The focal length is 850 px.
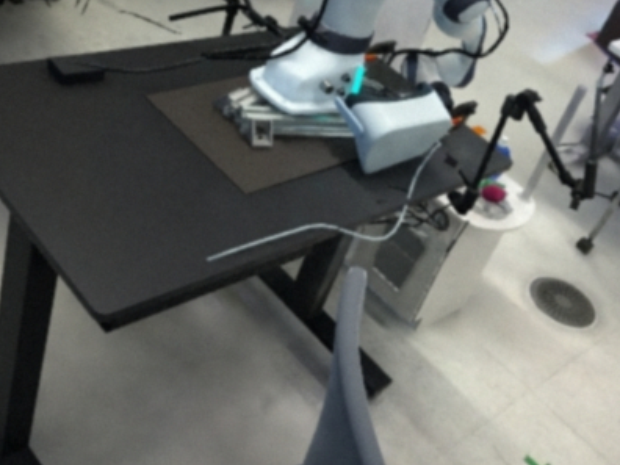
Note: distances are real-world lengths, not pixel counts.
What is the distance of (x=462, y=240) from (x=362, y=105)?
0.817 metres

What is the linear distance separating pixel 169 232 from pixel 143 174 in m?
0.141

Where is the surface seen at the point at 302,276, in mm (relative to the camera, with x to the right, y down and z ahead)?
(-18, 111, 2189)

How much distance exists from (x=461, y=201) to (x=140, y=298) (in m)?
0.742

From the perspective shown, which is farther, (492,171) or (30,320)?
(492,171)

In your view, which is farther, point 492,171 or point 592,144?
point 492,171

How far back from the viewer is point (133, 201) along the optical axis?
4.382ft

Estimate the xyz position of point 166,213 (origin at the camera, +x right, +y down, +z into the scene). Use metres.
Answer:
(-0.223, -0.030, 1.336)

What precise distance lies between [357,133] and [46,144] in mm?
530

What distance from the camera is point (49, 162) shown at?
1.348 m

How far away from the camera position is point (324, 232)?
1.417m

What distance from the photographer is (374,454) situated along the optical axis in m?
0.850

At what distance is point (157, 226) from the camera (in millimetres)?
1307

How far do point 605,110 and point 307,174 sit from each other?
231.3 cm

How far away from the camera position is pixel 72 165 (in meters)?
1.359

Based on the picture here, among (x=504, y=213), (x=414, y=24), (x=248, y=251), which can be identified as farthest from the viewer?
(x=414, y=24)

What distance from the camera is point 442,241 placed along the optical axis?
2207 millimetres

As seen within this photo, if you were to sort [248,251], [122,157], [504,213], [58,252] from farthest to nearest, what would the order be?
[504,213] → [122,157] → [248,251] → [58,252]

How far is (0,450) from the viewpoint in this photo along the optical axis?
1683 mm

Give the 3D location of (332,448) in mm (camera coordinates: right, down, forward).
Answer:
(26, 246, 991)

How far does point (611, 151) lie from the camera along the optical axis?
143.82 inches

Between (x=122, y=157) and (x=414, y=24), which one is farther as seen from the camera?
(x=414, y=24)

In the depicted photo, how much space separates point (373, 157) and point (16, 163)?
0.610m
